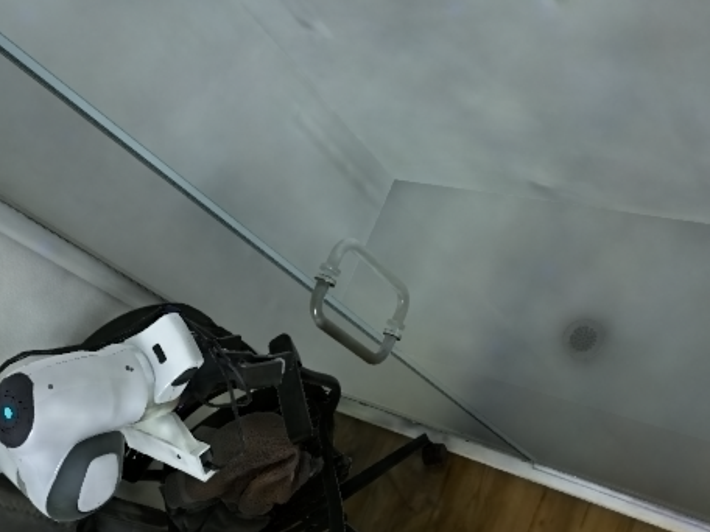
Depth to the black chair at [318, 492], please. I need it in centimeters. Approx. 178 centimeters.
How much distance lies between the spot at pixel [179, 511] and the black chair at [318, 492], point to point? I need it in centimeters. Approx. 35 centimeters.
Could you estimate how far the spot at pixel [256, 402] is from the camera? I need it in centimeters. Approx. 197 centimeters.
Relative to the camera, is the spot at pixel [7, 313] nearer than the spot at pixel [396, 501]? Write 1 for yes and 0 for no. 1
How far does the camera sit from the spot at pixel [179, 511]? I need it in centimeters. Approx. 190 centimeters.
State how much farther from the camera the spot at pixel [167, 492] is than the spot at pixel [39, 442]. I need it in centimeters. Approx. 108 centimeters.
